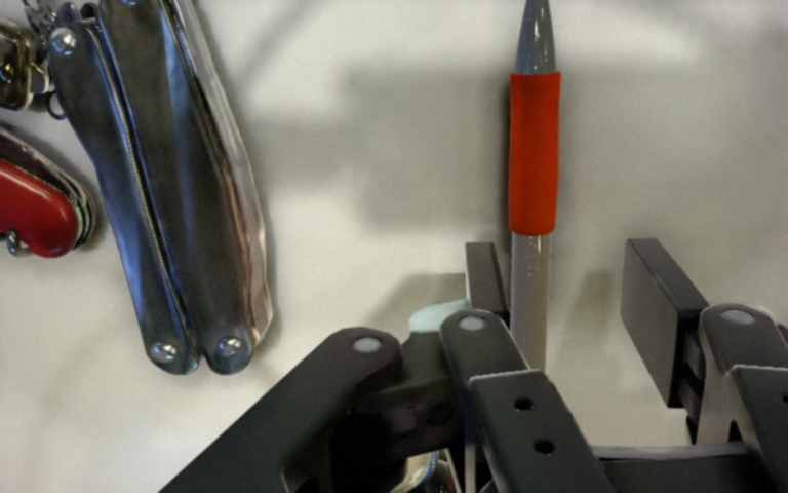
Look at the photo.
Question: In this image, is the grey pen located at column 534, row 95 less than 9.7 centimeters from the tips of the fingers? (yes/no)
Answer: Yes

Question: Looking at the image, does the surface at column 504, row 179 sit to the right of the end effector? (yes/no)
Answer: No

Question: How far off is the surface at column 537, row 82 from the hand's fingertips? Measure in cm. Round it. Just the number.
Answer: 5

Question: Should the TCP slide left or right to align with the surface at column 136, row 343?
Answer: left

Question: Estimate the vertical offset, in the gripper's frame, from the end-effector axis to the surface at column 504, row 179. Measure in cm. Round it.
Answer: 2 up

